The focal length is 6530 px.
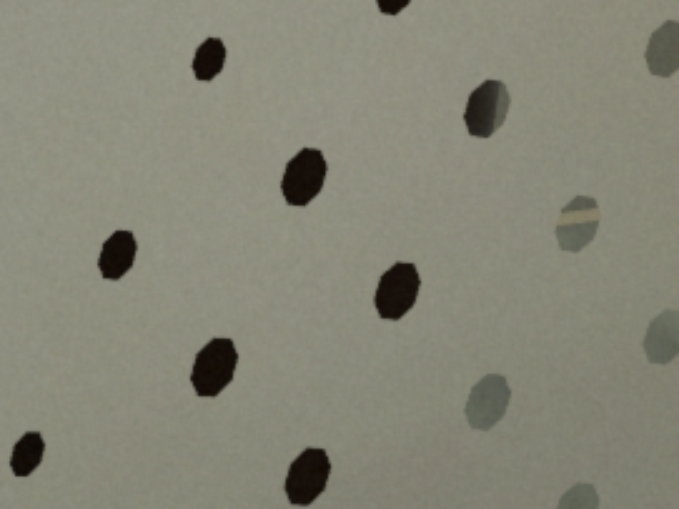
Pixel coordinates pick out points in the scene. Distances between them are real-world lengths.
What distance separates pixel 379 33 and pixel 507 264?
0.107ft

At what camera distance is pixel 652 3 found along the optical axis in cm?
65.8

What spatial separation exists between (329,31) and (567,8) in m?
0.033

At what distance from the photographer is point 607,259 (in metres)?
0.663

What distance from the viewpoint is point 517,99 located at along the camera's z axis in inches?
25.55

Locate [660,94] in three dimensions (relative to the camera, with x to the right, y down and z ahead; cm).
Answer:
(3.3, -1.6, 66.2)

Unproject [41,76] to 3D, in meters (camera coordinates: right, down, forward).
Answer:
(-0.027, -0.016, 0.600)

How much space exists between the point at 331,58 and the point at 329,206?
1.5 cm

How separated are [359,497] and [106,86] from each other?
0.061 m

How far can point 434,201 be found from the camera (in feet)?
2.114

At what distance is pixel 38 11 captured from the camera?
0.598 m

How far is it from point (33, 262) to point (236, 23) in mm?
32

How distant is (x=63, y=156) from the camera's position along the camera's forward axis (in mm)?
605

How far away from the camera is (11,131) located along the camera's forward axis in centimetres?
59.9

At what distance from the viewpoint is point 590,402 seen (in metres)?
0.666

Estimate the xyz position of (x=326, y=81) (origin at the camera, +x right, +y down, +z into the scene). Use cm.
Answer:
(-0.1, -1.7, 63.0)

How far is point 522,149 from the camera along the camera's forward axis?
25.63 inches

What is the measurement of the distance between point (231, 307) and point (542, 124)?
44mm
